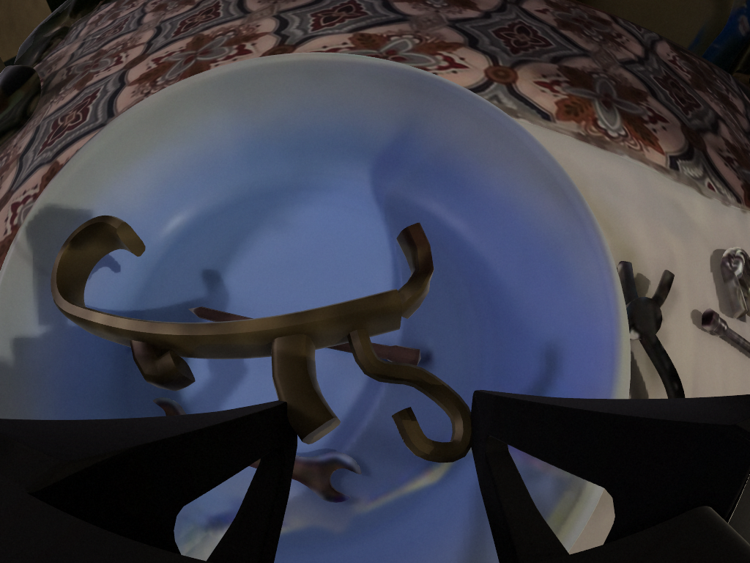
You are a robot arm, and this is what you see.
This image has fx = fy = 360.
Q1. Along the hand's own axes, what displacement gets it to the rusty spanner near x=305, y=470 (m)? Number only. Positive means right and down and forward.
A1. -0.037, +0.069, +0.064

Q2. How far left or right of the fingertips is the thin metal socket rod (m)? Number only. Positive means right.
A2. +0.272

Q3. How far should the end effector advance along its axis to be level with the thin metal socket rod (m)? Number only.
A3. 0.101

